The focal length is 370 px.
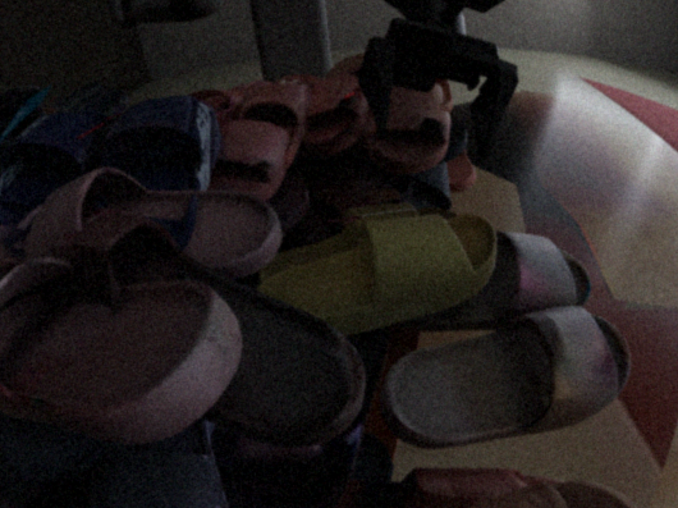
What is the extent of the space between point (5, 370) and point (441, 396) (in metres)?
0.328

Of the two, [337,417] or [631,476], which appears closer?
[337,417]

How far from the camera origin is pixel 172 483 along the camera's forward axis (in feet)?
0.604

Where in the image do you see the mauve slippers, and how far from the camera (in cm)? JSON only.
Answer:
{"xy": [87, 360], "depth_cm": 15.4}

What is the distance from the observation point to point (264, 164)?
0.378 m

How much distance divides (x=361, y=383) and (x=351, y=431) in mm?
110

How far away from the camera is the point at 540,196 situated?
189.9cm

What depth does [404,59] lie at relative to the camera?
31.1cm

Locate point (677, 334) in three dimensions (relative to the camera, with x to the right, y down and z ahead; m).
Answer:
(1.473, 0.395, 1.104)

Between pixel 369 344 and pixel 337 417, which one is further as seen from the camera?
pixel 369 344

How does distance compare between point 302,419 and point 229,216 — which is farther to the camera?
point 229,216

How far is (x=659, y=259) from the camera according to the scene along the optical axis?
55.91 inches

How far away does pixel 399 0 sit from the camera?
1.024 ft

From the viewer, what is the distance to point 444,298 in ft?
0.966

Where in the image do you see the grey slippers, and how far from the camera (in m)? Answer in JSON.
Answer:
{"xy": [568, 357], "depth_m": 0.246}

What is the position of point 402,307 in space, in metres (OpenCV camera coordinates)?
(0.051, 0.044, 0.295)

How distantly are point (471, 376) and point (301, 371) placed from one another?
0.169 m

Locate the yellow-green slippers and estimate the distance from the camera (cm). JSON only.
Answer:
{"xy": [433, 259], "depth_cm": 28.5}

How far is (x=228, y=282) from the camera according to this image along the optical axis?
22.2cm

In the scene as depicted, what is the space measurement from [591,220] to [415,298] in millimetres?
1951
